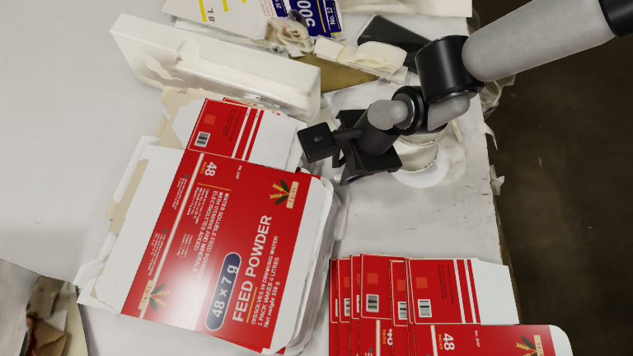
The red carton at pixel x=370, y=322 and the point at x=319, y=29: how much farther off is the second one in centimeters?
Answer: Roughly 22 cm.
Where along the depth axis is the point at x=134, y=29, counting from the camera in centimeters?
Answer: The camera is 66 cm from the point at x=134, y=29.
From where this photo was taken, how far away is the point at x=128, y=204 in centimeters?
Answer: It's 58 cm away.
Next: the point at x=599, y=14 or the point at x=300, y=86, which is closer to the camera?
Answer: The point at x=599, y=14 is nearer.
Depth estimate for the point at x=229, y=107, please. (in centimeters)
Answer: The camera is 65 cm from the point at x=229, y=107.
